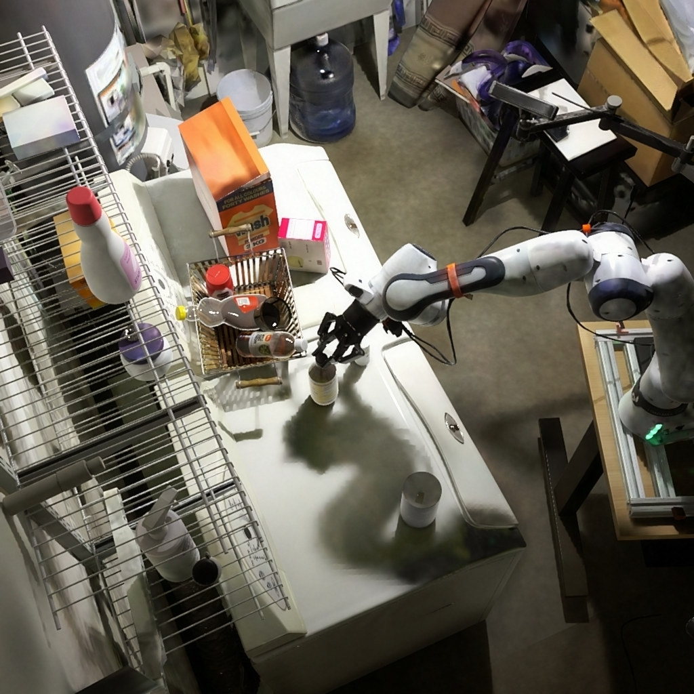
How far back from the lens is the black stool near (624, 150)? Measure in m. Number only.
2.76
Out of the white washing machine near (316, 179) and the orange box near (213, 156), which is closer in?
orange box
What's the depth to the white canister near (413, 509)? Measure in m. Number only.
1.81
